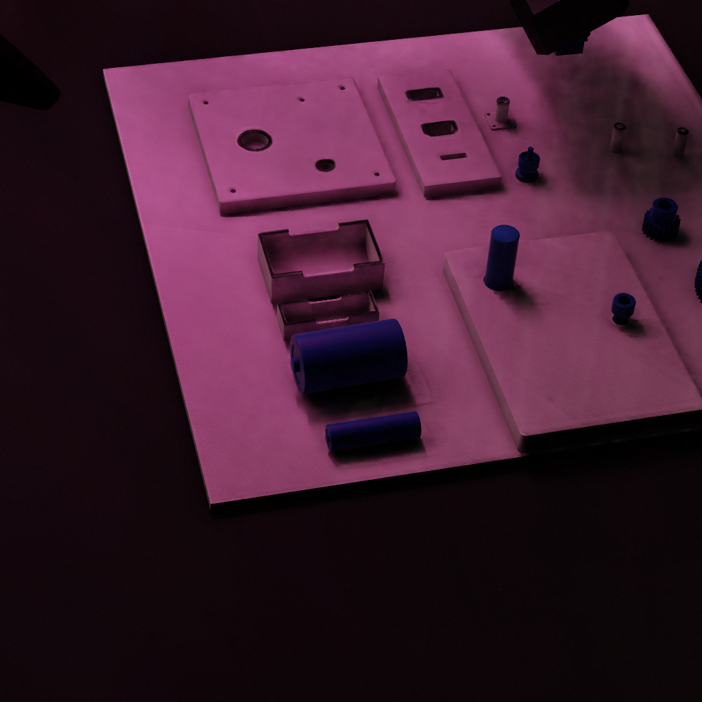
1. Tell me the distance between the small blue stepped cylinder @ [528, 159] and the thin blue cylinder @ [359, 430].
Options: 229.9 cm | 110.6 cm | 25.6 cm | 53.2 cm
25.6 cm
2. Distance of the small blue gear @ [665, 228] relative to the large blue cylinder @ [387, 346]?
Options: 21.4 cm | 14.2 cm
21.4 cm
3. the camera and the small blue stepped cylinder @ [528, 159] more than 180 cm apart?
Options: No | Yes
No
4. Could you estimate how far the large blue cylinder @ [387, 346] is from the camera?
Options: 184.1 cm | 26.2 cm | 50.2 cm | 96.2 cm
96.2 cm
